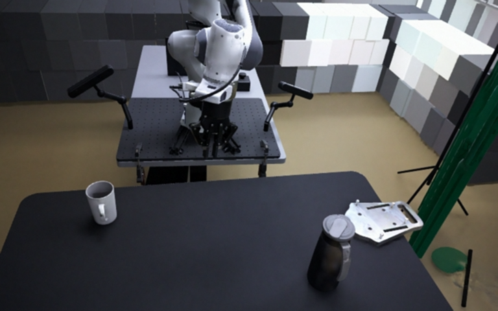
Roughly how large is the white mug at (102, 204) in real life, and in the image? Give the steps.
Actual size ≈ 14.6 cm
Opposite edges: (97, 181), (108, 224)
Apparent size = √((108 − 97)² + (224 − 181)²) = 44 px
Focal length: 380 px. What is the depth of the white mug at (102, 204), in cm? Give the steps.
Depth = focal length × actual size ÷ apparent size = 380 × 14.6 ÷ 44 = 126.1 cm
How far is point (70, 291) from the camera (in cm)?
105.5
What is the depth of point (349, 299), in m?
1.102
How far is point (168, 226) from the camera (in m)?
1.269
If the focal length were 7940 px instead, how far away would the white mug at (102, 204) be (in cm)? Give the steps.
Depth = focal length × actual size ÷ apparent size = 7940 × 14.6 ÷ 44 = 2634.6 cm
